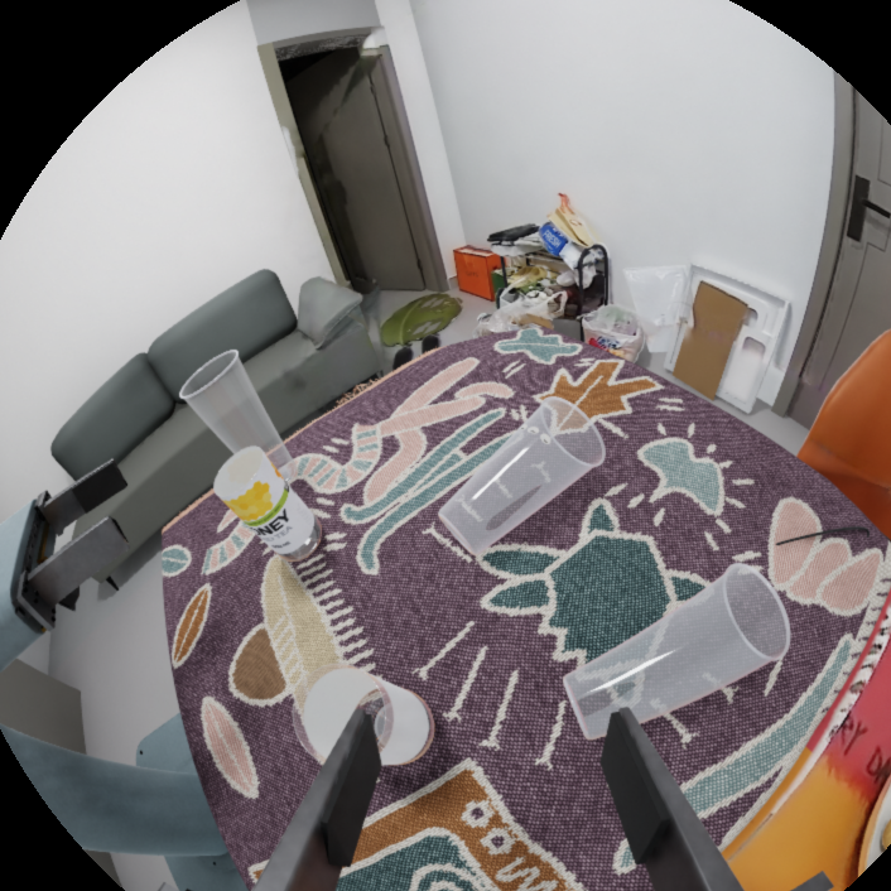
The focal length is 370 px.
Only counting the approach direction, the drink bottle at (241, 478) is forward of the fingertip plane by 20.4 centimeters.
Relative to the camera, the spot at (494, 786) sits at a depth of 19.7 centimeters.
You point straight at the drink bottle at (241, 478) after moving 23.7 centimeters to the left and 8.1 centimeters up.
Ignoring sideways offset, the frosted clear cup at (625, 675) is ahead of the fingertips along the gripper's pointing direction by 7.3 centimeters.
The up/down move of the end effector in its own frame that lines it up with the spot at (812, 534) is 3.5 centimeters up.
The spot at (545, 528) is located 22.6 centimeters from the end effector's fingertips.
On the wrist cam picture, the spot at (494, 786) is away from where the fingers aim, vertically, by 11.9 centimeters down.
